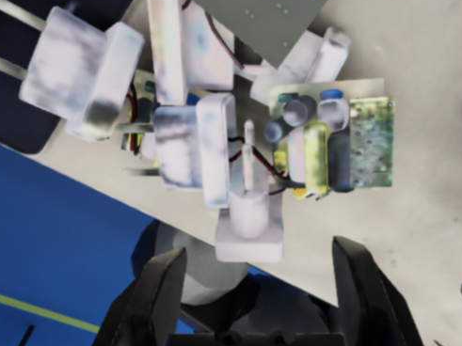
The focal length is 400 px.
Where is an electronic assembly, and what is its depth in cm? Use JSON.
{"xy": [316, 133], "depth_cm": 15.0}
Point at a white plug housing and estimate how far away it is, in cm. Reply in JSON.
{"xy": [264, 228], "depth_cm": 16.4}
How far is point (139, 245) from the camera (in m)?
0.40
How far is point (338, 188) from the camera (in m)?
0.15
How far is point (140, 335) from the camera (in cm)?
11.2
